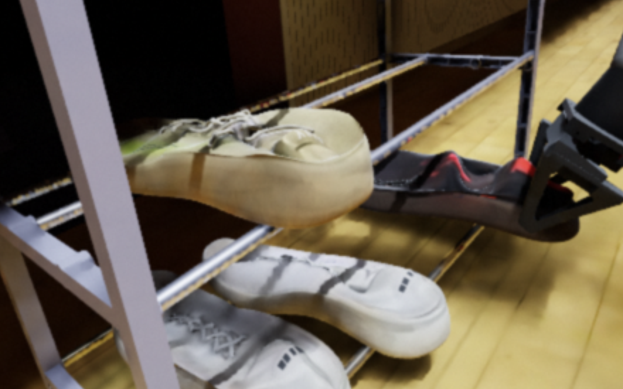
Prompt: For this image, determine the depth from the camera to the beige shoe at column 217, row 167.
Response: 267 millimetres from the camera.

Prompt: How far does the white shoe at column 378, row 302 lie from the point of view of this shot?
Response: Approximately 406 millimetres.

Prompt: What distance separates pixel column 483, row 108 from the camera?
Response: It's about 1106 millimetres away.

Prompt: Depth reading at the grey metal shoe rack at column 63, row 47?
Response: It's 154 millimetres away.

